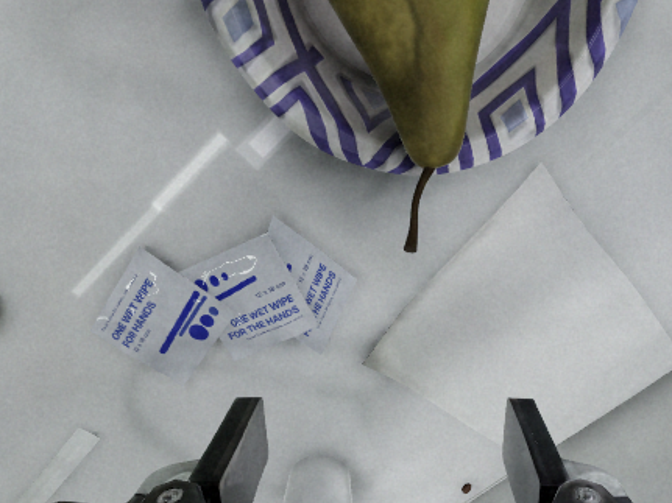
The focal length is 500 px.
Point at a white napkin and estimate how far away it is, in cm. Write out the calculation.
Pixel: (507, 315)
Opposite edges: (427, 400), (614, 261)
Size in the image = sqrt((614 - 427)**2 + (400 - 261)**2) = 233 px
Physical size ~ 12.7 cm
Distance = focal length * physical size / size in the image = 500 * 12.7 / 233 = 27.3 cm
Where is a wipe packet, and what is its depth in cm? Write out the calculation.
Pixel: (265, 302)
Opposite edges: (222, 252), (274, 344)
Size in the image = sqrt((274 - 222)**2 + (344 - 252)**2) = 106 px
Physical size ~ 5.5 cm
Distance = focal length * physical size / size in the image = 500 * 5.5 / 106 = 25.9 cm
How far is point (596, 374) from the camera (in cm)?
29.7
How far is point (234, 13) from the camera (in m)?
0.16
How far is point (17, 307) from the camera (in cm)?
24.4
